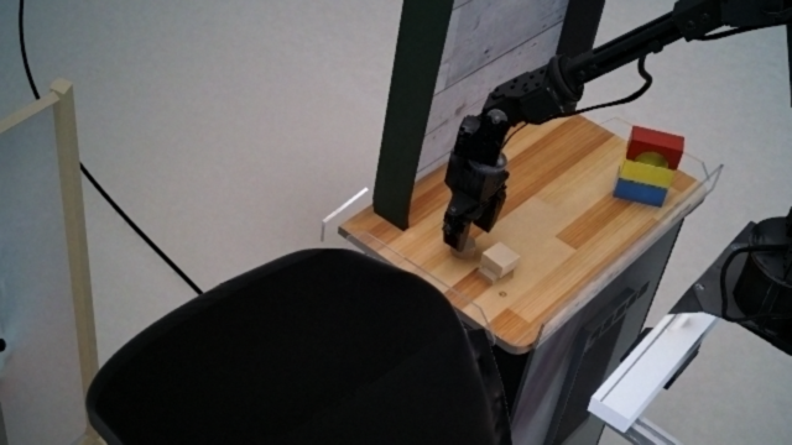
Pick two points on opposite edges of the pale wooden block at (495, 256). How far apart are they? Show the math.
Real size ~ 3.6 cm
Opposite edges: (486, 249), (513, 269)
Apparent size = sqrt((513 - 486)**2 + (269 - 249)**2) = 34 px
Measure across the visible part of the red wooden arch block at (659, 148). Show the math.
Real size ~ 6.5 cm
Opposite edges: (627, 141), (682, 154)
Apparent size = sqrt((682 - 627)**2 + (154 - 141)**2) = 57 px
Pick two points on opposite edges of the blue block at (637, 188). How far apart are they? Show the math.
Real size ~ 6.2 cm
Opposite edges: (615, 181), (664, 198)
Apparent size = sqrt((664 - 615)**2 + (198 - 181)**2) = 52 px
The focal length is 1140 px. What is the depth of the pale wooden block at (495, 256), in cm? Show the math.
Depth = focal length * real size / apparent size = 1140 * 3.6 / 34 = 120.7 cm
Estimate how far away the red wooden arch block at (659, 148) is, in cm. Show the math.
Depth = focal length * real size / apparent size = 1140 * 6.5 / 57 = 130.0 cm
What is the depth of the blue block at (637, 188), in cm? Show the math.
Depth = focal length * real size / apparent size = 1140 * 6.2 / 52 = 135.9 cm
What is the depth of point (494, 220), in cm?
122.9
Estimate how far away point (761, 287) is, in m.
1.120
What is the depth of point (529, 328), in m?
1.179
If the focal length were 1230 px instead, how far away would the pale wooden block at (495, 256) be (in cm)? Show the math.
Depth = focal length * real size / apparent size = 1230 * 3.6 / 34 = 130.2 cm
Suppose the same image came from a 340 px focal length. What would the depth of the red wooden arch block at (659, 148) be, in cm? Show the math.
Depth = focal length * real size / apparent size = 340 * 6.5 / 57 = 38.8 cm
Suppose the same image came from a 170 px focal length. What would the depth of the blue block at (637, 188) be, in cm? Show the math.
Depth = focal length * real size / apparent size = 170 * 6.2 / 52 = 20.3 cm
